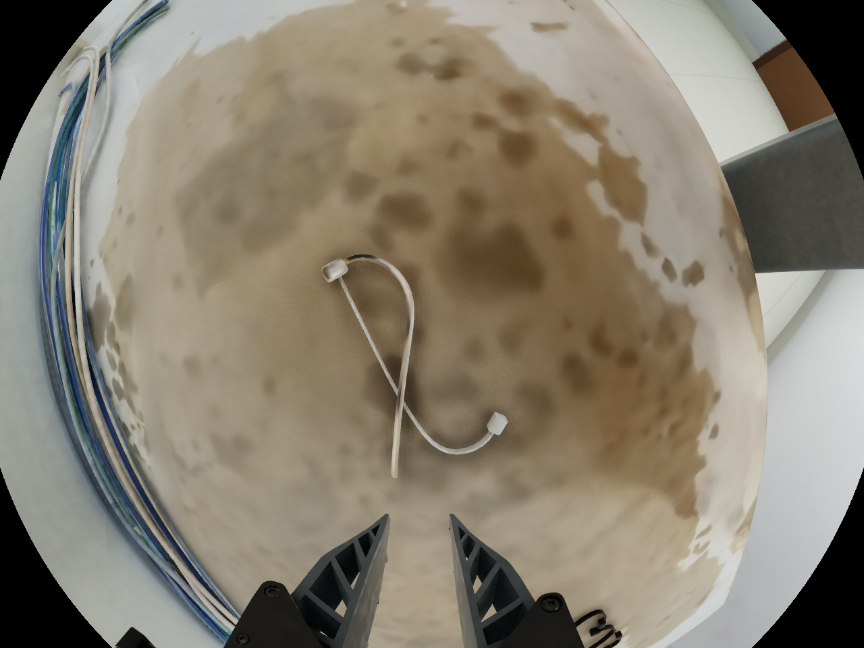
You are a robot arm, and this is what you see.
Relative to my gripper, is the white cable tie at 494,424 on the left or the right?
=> For the white cable tie at 494,424, it's right.
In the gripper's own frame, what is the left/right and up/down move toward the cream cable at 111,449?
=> Move the gripper 249 mm to the left and 14 mm down.
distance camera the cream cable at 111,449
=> Approximately 139 mm.
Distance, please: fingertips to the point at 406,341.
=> Distance is 84 mm.
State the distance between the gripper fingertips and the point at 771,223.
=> The gap is 367 mm.
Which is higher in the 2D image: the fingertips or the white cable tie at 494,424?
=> The white cable tie at 494,424 is higher in the 2D image.
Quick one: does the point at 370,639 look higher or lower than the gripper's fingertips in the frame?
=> The point at 370,639 is lower in the frame.
